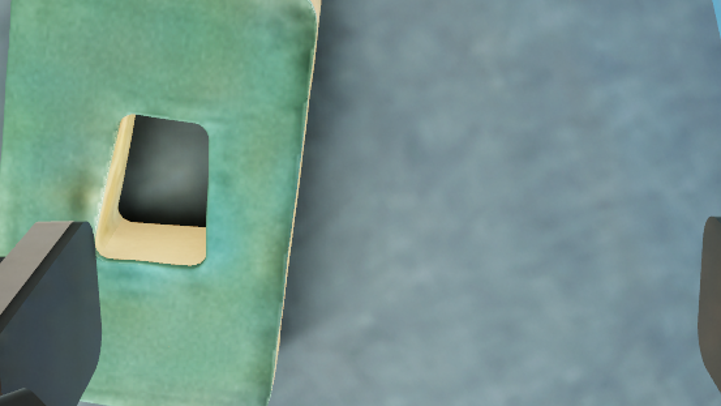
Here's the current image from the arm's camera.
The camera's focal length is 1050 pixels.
end effector tip to the spot at (97,377) distance: 5.2 inches.
